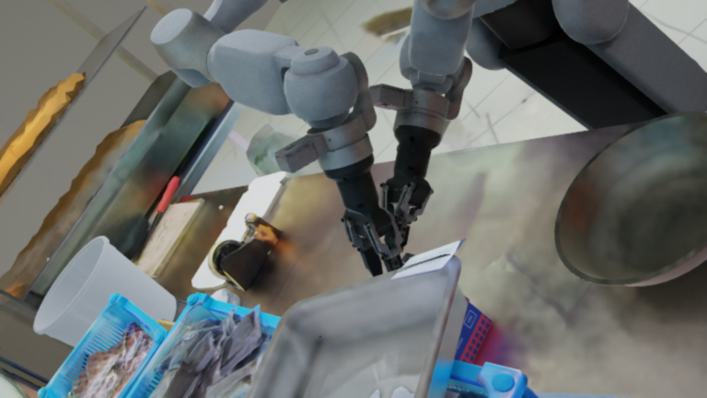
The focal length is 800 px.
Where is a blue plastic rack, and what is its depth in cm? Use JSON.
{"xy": [191, 313], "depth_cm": 102.8}
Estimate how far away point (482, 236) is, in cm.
123.4
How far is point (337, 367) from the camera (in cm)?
70.9
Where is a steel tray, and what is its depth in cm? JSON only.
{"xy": [409, 322], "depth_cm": 68.3}
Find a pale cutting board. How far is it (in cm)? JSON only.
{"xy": [175, 219], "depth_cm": 237.5}
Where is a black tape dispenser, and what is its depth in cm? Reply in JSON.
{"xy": [224, 266], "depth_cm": 171.3}
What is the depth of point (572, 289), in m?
1.02
